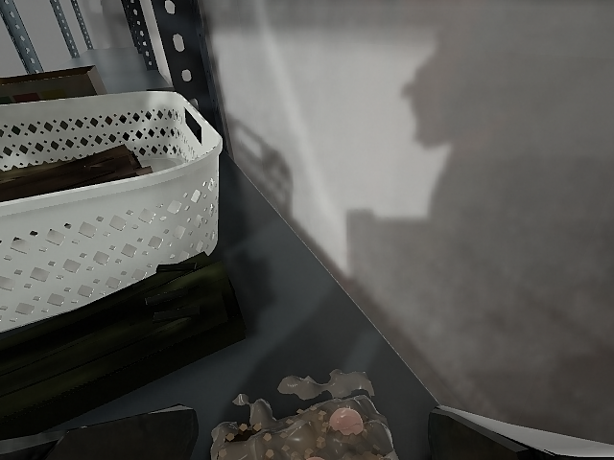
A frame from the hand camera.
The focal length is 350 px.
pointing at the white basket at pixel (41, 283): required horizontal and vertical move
You'd go 0.123m to the left and 0.011m up.
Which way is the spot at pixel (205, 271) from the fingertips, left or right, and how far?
Roughly 0.056m to the left for the spot at pixel (205, 271).
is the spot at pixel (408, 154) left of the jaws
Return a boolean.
False
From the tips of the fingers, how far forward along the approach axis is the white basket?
About 0.055m along the axis.
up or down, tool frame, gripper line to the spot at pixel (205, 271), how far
0.009m up.
